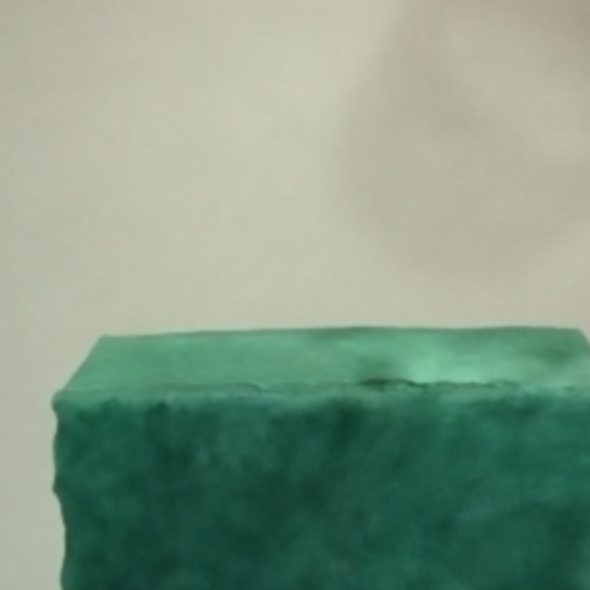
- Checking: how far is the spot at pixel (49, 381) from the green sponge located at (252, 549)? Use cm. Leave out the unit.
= 16.8
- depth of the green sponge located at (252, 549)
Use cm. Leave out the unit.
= 9.9
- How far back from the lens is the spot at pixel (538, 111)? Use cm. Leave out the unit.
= 22.9
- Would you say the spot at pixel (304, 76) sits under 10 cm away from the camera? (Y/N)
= N.
